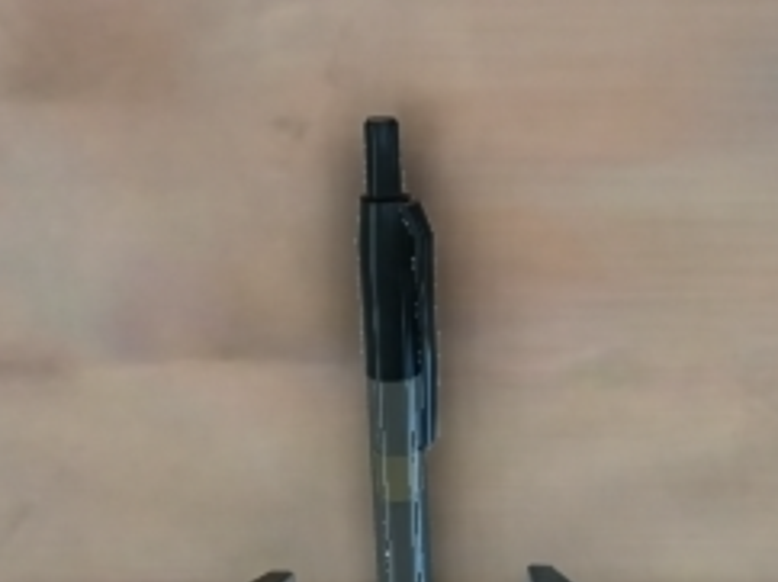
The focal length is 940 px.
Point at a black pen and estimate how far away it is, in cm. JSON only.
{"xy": [390, 371], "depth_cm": 15.3}
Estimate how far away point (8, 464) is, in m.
0.167
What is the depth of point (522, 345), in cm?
16.4
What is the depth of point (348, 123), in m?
0.154
